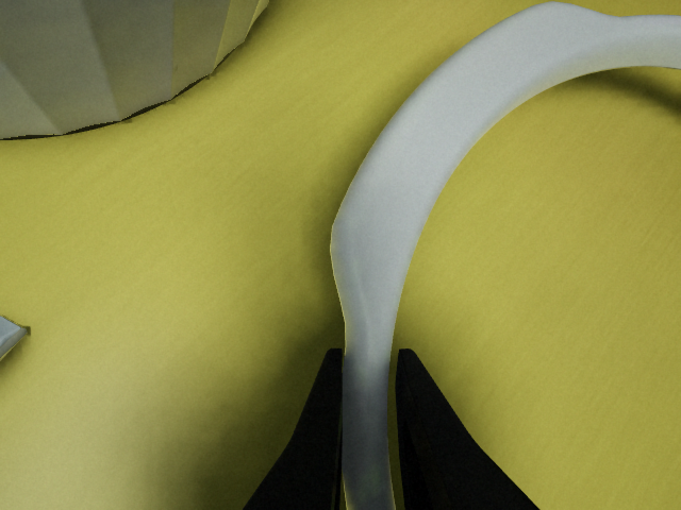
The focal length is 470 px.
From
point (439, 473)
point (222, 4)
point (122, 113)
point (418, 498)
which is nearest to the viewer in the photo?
point (439, 473)

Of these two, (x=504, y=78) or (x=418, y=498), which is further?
(x=504, y=78)

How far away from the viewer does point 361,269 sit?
107 mm

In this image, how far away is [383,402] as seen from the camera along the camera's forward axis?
0.105 meters

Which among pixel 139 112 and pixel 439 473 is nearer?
pixel 439 473

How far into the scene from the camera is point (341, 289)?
0.110 metres

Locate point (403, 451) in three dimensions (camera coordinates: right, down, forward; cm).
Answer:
(1.4, 4.2, 10.1)

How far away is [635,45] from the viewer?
142mm

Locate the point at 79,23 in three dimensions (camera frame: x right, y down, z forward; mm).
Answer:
(-50, -44, 90)

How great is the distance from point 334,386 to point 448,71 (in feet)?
0.275

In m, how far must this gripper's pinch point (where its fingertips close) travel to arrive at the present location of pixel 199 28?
0.095

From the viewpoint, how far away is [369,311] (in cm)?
10.6

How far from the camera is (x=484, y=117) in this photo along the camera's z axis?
0.400 ft

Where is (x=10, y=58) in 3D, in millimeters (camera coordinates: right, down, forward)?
(-65, -39, 93)

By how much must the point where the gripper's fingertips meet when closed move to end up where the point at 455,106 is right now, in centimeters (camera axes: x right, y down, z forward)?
(2.2, -6.4, 0.7)

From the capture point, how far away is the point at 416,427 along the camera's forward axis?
0.282 ft

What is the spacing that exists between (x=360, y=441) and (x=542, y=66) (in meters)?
0.109

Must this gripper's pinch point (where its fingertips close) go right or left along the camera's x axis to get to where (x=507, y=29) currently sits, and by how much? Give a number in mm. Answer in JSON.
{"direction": "right", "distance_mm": 38}

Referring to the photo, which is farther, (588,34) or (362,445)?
(588,34)

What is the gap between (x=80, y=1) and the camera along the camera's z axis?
0.276 ft

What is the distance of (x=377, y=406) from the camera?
103 mm

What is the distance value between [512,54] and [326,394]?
10.1 centimetres

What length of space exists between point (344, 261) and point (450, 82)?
0.055 metres

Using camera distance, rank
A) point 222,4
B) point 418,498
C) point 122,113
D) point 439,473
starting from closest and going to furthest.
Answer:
point 439,473 → point 418,498 → point 222,4 → point 122,113

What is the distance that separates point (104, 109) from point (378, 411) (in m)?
0.109

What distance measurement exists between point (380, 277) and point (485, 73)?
0.062 metres

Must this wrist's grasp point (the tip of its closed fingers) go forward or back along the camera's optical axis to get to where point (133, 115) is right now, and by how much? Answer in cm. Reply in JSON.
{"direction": "forward", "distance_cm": 3.4}
